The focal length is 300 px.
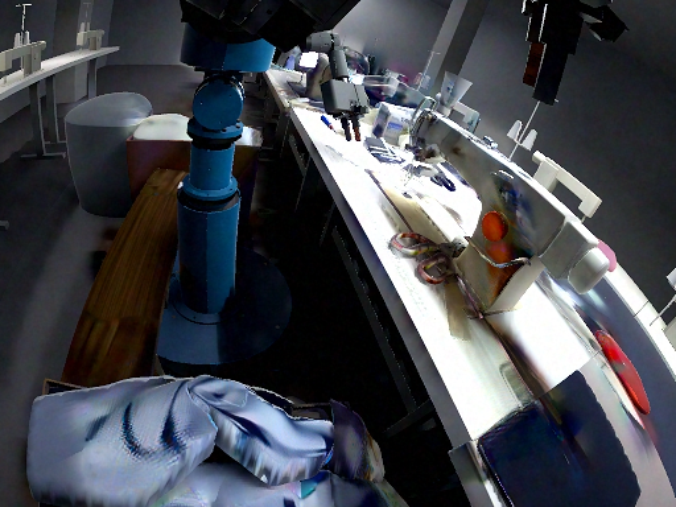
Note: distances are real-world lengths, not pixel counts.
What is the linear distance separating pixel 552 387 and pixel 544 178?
1516mm

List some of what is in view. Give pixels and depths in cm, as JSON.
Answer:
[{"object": "navy cloth", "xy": [565, 440], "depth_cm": 28.5}, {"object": "sewing machine", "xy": [543, 234], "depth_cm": 36.3}, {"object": "scissors", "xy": [446, 258], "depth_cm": 53.2}]

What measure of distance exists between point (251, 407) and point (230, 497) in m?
0.134

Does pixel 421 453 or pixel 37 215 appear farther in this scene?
pixel 37 215

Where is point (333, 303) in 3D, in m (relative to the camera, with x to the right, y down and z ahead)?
(-0.022, 0.235, 1.400)

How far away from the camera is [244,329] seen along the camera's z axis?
0.850 meters

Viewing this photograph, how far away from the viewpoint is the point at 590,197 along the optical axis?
116.2 centimetres

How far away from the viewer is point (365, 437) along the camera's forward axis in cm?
44.0

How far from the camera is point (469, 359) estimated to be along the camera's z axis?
37.3cm

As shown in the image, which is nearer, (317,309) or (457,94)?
(457,94)

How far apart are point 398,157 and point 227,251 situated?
1.925 ft

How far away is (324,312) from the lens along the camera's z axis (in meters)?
1.340

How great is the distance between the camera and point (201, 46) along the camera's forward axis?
1.139ft

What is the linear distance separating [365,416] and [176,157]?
124.2 centimetres

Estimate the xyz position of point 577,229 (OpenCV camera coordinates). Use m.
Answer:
(0.336, -0.034, 0.323)

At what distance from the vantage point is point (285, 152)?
225.4cm

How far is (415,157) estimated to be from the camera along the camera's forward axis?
0.676 meters

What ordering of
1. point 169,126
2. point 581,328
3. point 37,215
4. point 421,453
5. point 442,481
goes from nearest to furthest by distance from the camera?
point 581,328
point 442,481
point 421,453
point 169,126
point 37,215
